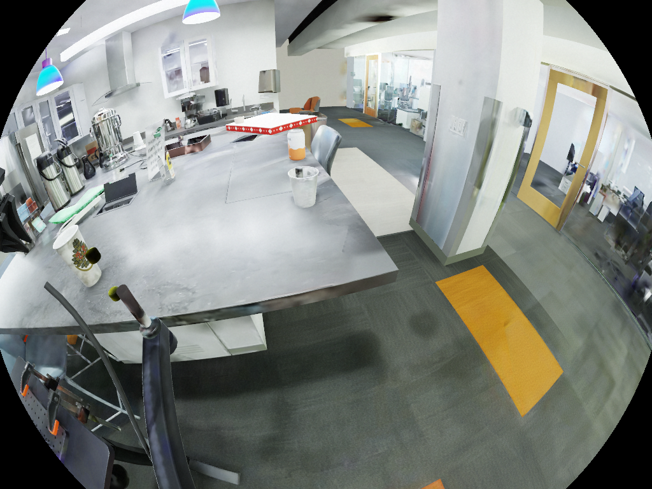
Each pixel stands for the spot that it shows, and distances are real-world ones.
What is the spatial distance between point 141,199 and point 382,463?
1.595 meters

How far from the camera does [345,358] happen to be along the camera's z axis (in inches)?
49.12

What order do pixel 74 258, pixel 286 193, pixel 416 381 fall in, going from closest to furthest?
1. pixel 74 258
2. pixel 286 193
3. pixel 416 381

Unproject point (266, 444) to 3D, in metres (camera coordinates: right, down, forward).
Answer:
(-0.296, 0.994, 0.854)

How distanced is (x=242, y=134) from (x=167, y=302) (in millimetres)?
1274

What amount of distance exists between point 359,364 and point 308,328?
38.8cm

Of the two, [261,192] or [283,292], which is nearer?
[283,292]

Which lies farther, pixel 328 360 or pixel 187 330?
pixel 328 360

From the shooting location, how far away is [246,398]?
1.042 meters

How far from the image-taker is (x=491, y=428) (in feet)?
2.632

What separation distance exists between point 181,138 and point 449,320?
2111 mm

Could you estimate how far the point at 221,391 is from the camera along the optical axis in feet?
3.465

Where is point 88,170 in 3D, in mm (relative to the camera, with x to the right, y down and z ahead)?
(-1804, -559, 1080)

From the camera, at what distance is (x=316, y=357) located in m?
1.252

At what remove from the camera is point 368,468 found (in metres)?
0.755

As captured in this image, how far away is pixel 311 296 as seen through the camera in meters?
0.426

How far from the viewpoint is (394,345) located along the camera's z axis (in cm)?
129.7
